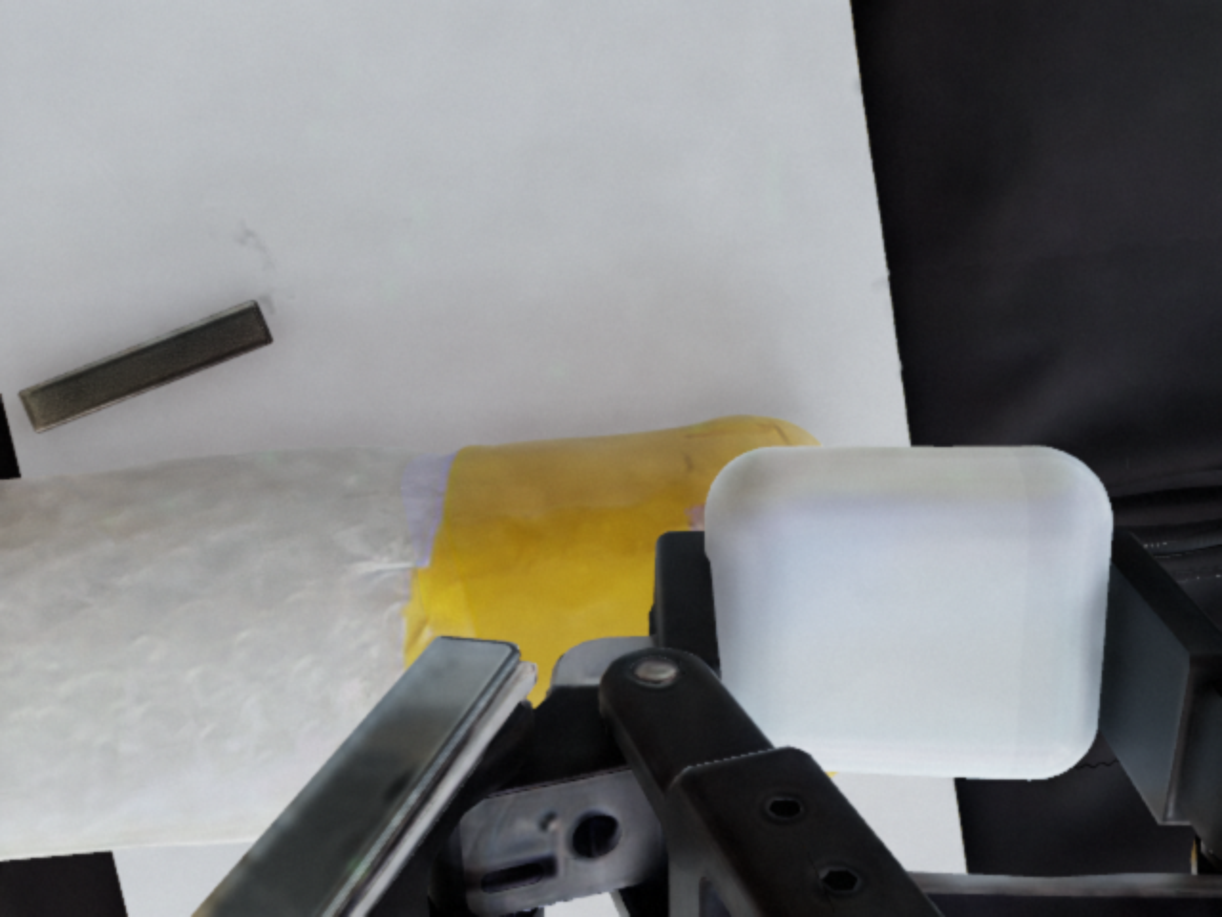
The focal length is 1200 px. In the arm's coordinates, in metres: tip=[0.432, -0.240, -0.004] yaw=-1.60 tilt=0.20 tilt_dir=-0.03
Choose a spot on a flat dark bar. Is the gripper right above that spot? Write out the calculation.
Flat dark bar: at (77, 388)
Where the gripper would land: (828, 506)
Gap right in the image ≈ -0.161 m
Gap up in the image ≈ 0.019 m
Image right, in the arm's axes = (cos(yaw), sin(yaw)) = (cos(-1.60), sin(-1.60)) = (-0.029, -1.000)
Image up, in the arm's axes = (-sin(yaw), cos(yaw)) = (1.000, -0.029)
Move = gap right × image right + gap up × image up = -0.161 × (-0.029, -1.000) + 0.019 × (1.000, -0.029) = (0.024, 0.160) m
Goal = tip + move = (0.432, -0.240) + (0.024, 0.160) = (0.456, -0.080) m
Length of the move = √(0.024² + 0.160²) = 0.162 m
Lined up (within 0.02 m)? 0.162 ≥ 0.02, so no
